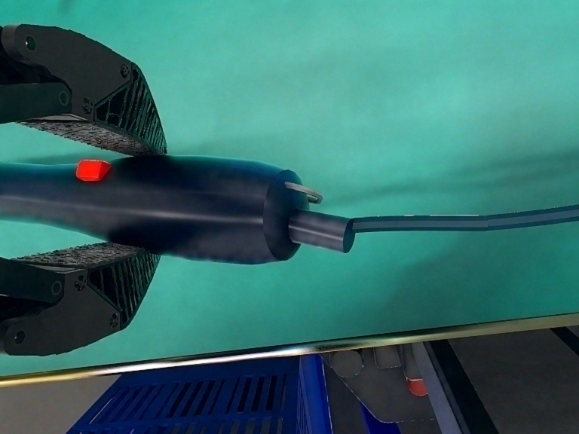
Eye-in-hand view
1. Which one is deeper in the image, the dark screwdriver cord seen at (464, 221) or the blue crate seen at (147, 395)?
The blue crate
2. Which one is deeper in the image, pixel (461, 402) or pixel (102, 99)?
Pixel (461, 402)
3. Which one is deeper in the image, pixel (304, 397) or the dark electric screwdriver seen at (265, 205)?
Pixel (304, 397)
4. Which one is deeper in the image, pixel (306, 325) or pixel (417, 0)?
Pixel (306, 325)
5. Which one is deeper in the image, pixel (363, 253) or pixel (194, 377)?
Pixel (194, 377)
